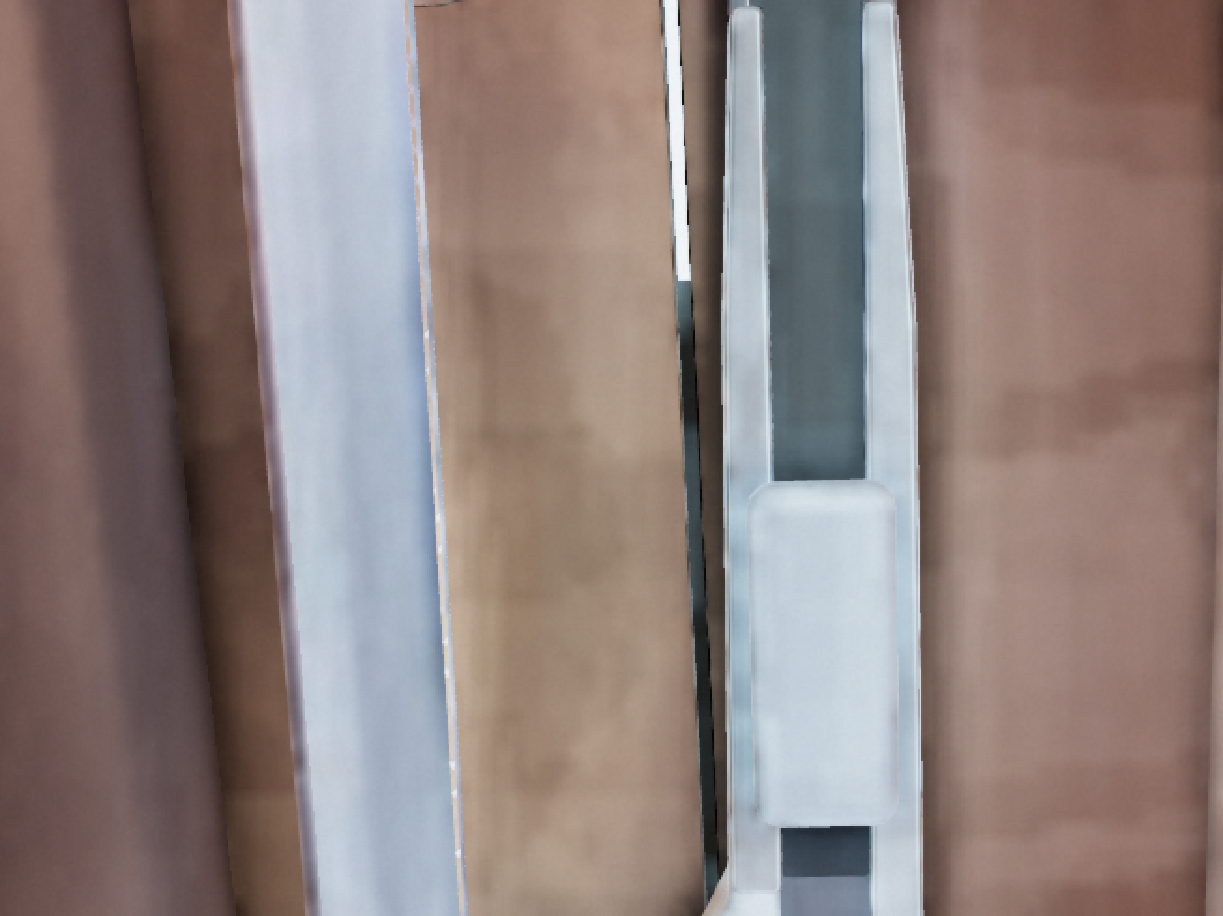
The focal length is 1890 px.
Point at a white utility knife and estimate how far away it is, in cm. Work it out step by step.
Position in the image: (800, 87)
Opposite edges: (723, 455), (917, 455)
Size in the image = 917 - 723 = 194 px
Actual size ≈ 1.8 cm
Distance from the camera = focal length · actual size / size in the image = 1890 · 1.8 / 194 = 17.5 cm
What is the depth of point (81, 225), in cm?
16.7
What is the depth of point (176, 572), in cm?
19.1
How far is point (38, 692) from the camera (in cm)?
15.2
